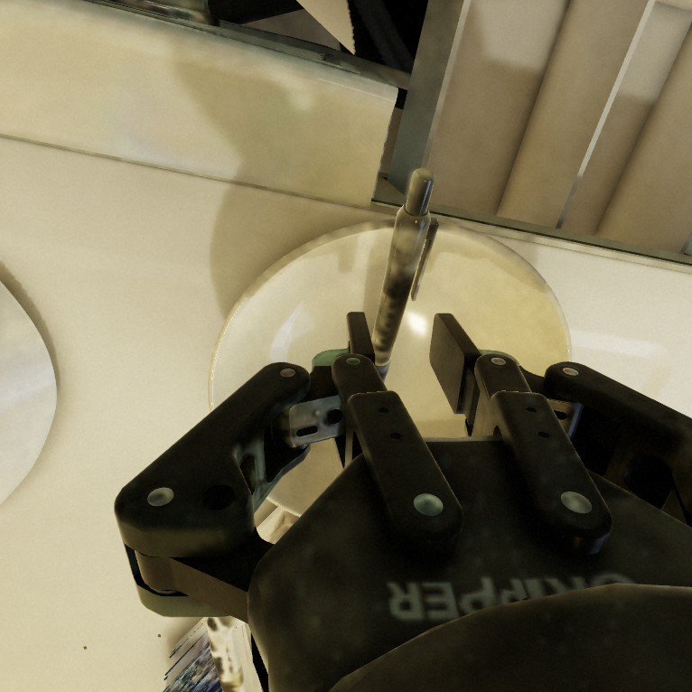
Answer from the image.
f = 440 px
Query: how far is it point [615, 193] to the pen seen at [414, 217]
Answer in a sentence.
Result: The direct distance between point [615, 193] and the pen seen at [414, 217] works out to 267 millimetres.
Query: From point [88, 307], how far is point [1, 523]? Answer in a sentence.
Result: Point [1, 523] lies at a distance from point [88, 307] of about 159 millimetres.
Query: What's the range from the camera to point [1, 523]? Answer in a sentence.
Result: In camera coordinates, point [1, 523] has a depth of 260 millimetres.
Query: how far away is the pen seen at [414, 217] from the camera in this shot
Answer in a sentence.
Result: The camera sees the pen seen at [414, 217] at a depth of 128 millimetres.
